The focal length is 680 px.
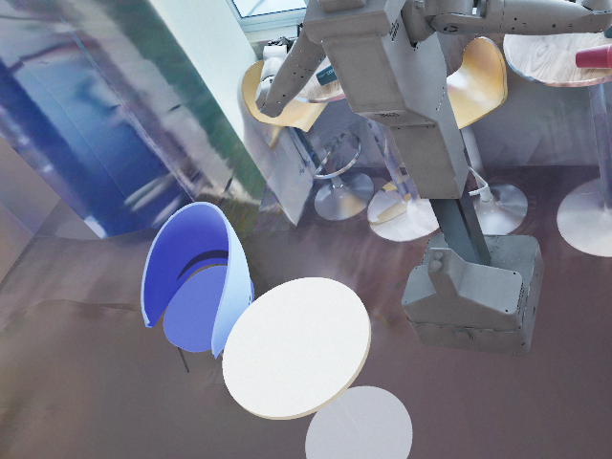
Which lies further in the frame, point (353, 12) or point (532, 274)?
point (532, 274)

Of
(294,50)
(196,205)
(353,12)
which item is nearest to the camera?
(353,12)

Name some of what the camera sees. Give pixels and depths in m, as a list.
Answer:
- blue chair (204, 229): 3.300 m
- stool (333, 202): 3.946 m
- pink cup (598, 54): 2.262 m

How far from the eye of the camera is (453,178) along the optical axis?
2494mm

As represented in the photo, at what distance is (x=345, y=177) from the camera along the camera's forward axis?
159.77 inches

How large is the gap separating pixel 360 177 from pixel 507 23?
2.077m

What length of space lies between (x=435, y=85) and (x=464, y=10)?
34.1 cm

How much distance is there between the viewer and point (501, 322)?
272.5 centimetres

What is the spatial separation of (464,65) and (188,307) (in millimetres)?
1716

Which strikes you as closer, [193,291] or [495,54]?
[495,54]

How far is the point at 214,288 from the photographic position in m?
3.324

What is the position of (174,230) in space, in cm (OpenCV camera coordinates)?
(-63.5, 0.7, 330.3)

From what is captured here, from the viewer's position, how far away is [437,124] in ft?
7.574

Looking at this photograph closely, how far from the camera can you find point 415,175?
8.364 feet

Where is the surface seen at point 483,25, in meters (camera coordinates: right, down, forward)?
(0.514, -0.592, 1.983)

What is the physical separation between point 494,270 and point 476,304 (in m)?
0.183

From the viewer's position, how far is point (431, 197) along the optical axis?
103.09 inches

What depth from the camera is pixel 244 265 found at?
306.6 centimetres
